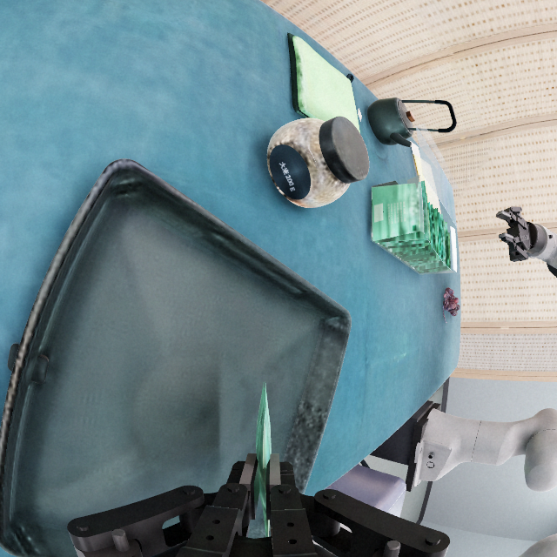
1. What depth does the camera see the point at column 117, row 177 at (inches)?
6.0 inches.
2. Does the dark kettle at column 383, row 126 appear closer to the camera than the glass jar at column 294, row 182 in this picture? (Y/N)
N.
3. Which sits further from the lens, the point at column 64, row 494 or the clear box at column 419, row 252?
The clear box at column 419, row 252.
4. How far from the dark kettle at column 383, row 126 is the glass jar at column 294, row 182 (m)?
0.308 metres.
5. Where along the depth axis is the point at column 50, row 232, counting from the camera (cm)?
14.4 centimetres.
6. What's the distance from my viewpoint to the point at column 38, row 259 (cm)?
13.8 centimetres.
